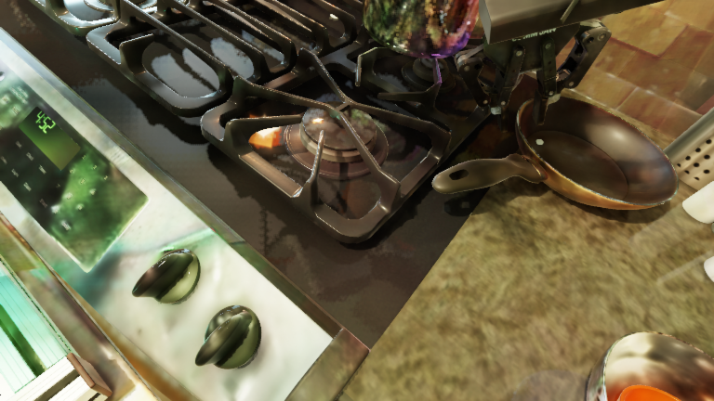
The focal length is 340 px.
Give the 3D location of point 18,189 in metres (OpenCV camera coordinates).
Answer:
(-0.352, -0.011, 0.350)

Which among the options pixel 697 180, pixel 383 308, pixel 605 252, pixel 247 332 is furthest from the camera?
pixel 697 180

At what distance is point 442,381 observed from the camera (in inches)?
10.13

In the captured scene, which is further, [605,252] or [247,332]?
[605,252]

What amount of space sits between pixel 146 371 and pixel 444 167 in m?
0.42

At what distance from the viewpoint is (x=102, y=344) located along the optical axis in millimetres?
323

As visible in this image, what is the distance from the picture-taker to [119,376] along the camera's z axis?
0.31 metres

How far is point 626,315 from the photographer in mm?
322

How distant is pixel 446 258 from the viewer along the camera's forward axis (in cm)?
32.9

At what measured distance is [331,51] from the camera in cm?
49.1

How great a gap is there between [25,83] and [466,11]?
523 mm

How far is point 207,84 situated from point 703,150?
0.66 metres

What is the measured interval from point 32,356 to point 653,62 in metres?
0.83

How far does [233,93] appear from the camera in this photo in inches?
14.72

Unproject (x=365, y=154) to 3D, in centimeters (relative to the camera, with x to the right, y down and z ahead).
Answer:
(0.8, -4.4, 32.0)

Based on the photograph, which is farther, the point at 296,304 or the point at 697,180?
the point at 697,180

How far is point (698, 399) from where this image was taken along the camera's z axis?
9.80 inches
